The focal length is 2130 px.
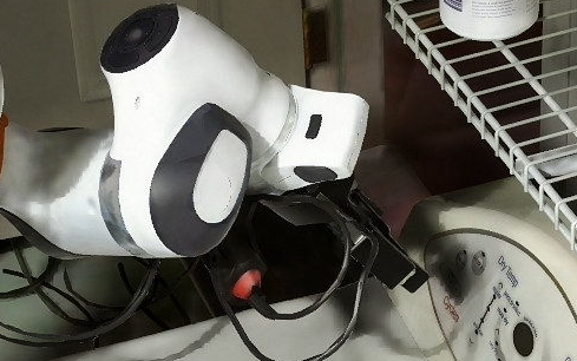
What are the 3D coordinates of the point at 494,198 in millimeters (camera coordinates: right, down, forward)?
(181, 16, 1860)

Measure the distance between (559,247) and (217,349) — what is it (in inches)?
13.26

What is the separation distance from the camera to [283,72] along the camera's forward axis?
10.411 ft

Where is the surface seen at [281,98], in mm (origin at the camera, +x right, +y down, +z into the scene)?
(-5, -61, 1592)

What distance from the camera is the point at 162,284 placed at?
337.4 centimetres

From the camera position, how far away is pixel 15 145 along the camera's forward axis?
1544 millimetres

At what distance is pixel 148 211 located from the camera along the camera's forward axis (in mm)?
1499

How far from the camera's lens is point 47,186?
5.121ft

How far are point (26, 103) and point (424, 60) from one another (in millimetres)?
1460

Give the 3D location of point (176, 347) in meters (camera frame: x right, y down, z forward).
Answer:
(-0.099, 0.148, 1.889)

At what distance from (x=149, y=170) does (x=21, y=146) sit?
109mm

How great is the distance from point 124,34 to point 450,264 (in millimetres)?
434

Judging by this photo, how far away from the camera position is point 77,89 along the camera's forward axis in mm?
3125

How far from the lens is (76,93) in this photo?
3128 millimetres

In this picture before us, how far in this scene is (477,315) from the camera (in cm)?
179.0

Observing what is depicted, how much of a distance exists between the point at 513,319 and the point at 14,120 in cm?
149.2

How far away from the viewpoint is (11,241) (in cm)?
347.3
